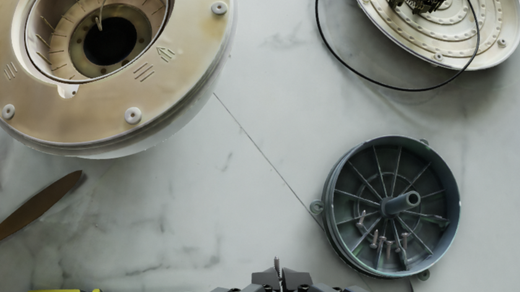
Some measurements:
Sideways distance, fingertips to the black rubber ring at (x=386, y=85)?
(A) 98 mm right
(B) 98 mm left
A
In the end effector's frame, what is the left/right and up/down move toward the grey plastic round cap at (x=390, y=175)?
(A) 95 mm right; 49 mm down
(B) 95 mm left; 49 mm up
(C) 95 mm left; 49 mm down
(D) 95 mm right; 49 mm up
D
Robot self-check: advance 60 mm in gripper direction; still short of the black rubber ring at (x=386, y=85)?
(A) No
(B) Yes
B
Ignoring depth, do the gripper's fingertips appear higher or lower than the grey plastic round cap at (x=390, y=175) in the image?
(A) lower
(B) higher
A
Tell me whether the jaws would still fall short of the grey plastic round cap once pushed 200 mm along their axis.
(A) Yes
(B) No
B
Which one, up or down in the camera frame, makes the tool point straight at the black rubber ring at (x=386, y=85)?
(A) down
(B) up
B
